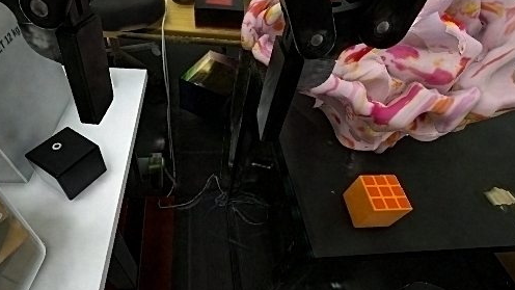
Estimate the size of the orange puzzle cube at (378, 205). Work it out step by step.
Real size ≈ 8.0 cm
Edge pixels: (368, 175), (386, 226)
Size in the image = √((386 − 368)² + (226 − 175)²) = 54 px
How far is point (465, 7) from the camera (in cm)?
35.2
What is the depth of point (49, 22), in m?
0.081
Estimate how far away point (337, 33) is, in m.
0.088
